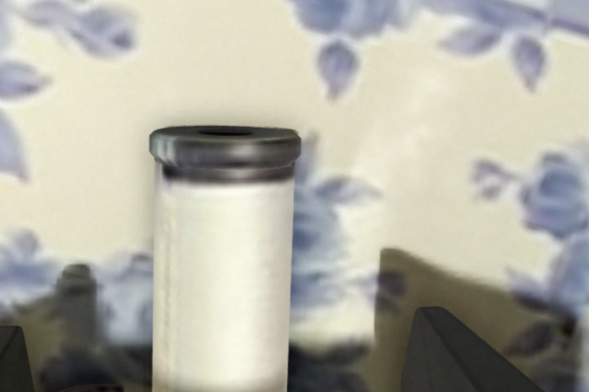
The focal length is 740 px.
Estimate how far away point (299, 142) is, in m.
0.098
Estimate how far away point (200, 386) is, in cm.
9.6
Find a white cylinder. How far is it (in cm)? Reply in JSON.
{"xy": [224, 352], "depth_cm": 9.5}
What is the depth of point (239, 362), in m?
0.096
